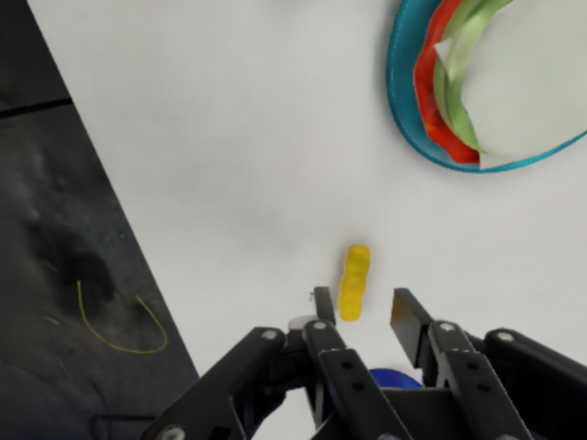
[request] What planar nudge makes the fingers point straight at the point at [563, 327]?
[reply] Right: 15.4 centimetres, down: 4.3 centimetres
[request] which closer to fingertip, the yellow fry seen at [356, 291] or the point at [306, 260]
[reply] The yellow fry seen at [356, 291]
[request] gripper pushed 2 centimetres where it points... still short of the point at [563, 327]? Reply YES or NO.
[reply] YES
